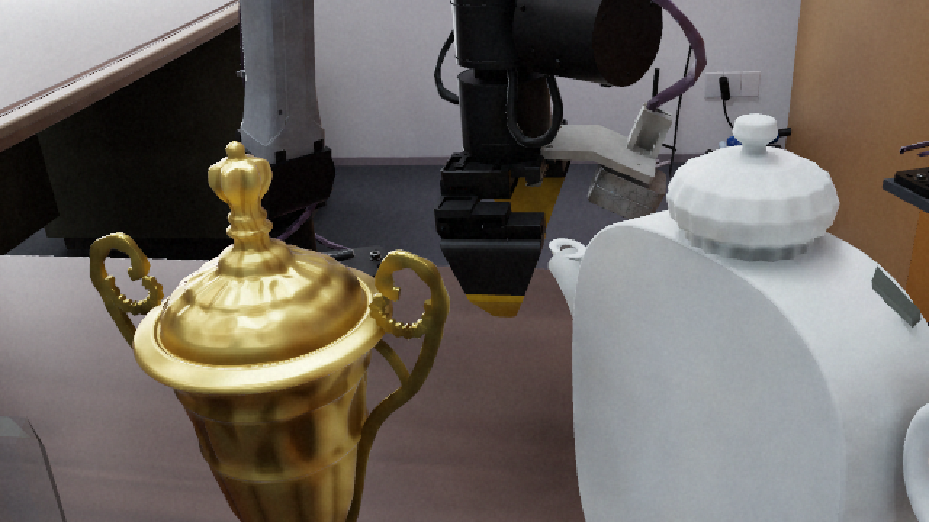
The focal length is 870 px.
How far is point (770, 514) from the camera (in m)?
0.29
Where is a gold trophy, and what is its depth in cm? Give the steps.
Pixel: (285, 389)
Endpoints: (181, 403), (415, 254)
Size in pixels = √((415 − 181)² + (403 − 254)²) = 277 px
True size ≈ 9.2 cm
Depth = focal length × true size / size in pixels = 870 × 9.2 / 277 = 28.9 cm
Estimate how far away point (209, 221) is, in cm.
240.1
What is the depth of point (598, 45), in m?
0.44
